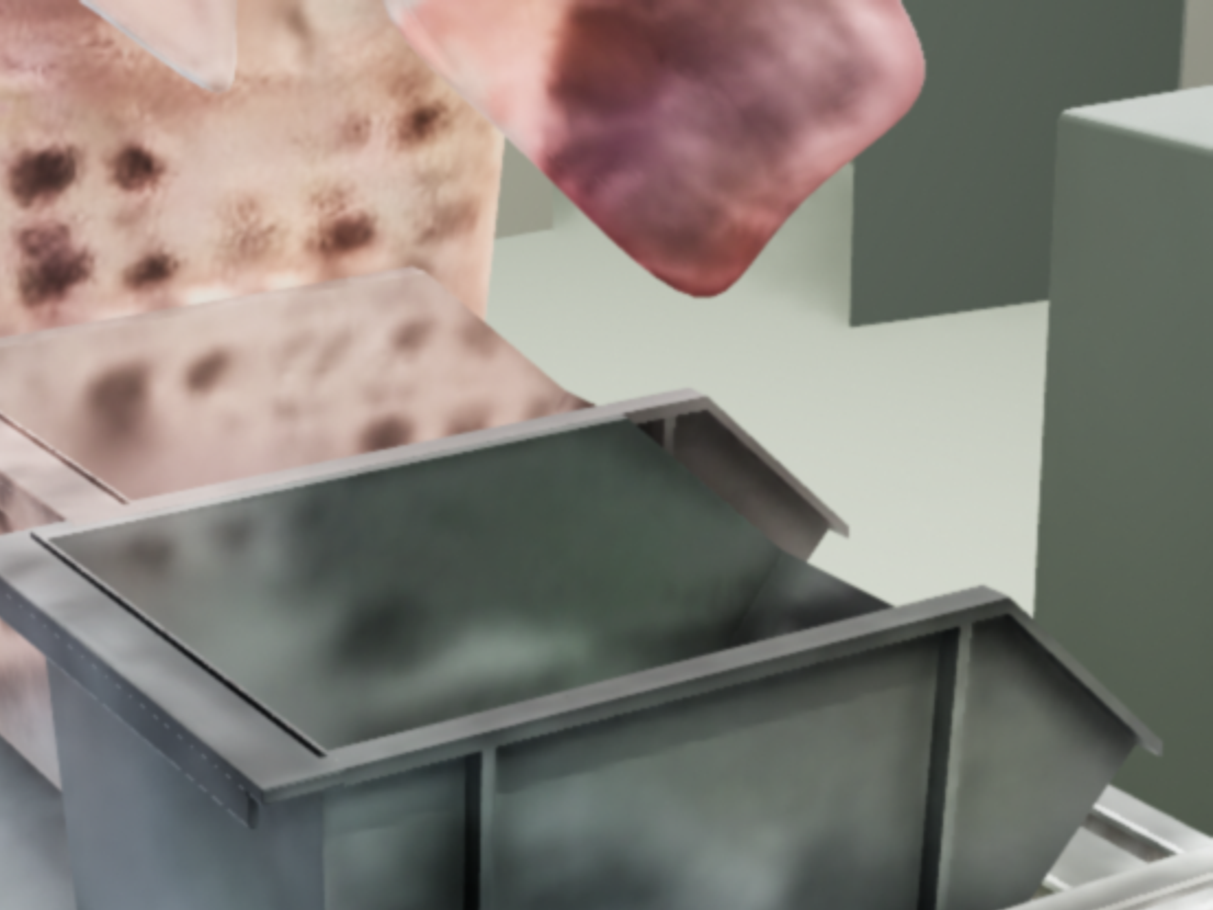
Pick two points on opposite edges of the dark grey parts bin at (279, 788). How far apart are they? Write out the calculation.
Real size: about 18.8 cm
Edges: (70, 853), (1076, 660)
Size in the image = sqrt((1076 - 70)^2 + (853 - 660)^2) = 1024 px
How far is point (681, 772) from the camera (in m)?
0.487
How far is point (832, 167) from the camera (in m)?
0.685
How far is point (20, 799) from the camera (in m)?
0.632
